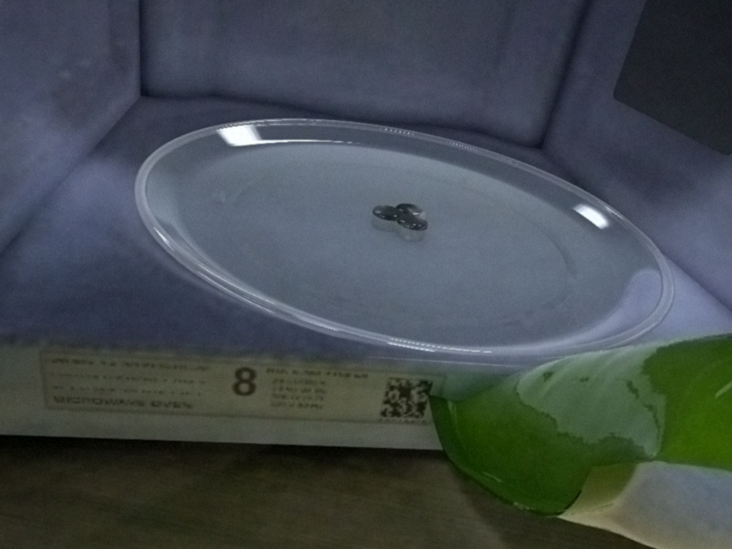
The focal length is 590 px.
Which one is less deep in the scene, point (28, 440) or the green white food packet at pixel (613, 457)?
A: the green white food packet at pixel (613, 457)
B: point (28, 440)
-> A
Point (721, 50) or point (337, 471): which one is farther away from the camera?
A: point (337, 471)
B: point (721, 50)
-> B
What's the camera depth reading for the glass turntable at pixel (386, 280)?
A: 89 centimetres
B: 37 centimetres
C: 57 centimetres
D: 24 centimetres
-> D
Is point (354, 448) located more distant from the camera compared to point (58, 529)?
A: No
B: Yes
-> B
